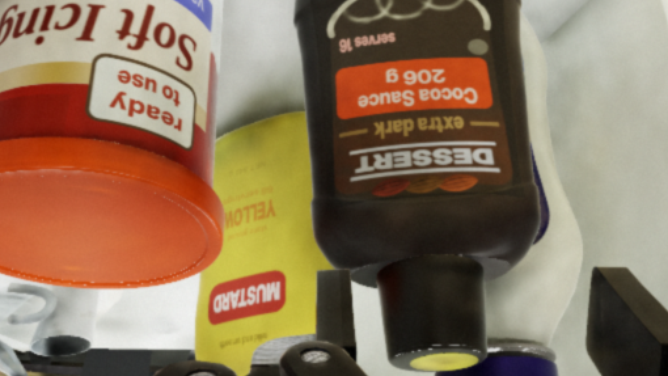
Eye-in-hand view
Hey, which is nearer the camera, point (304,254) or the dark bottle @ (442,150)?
The dark bottle @ (442,150)
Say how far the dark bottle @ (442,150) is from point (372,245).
38 millimetres
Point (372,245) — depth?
216 millimetres
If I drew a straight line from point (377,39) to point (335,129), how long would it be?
37 millimetres
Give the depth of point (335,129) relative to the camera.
239 millimetres
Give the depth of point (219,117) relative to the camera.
384 millimetres
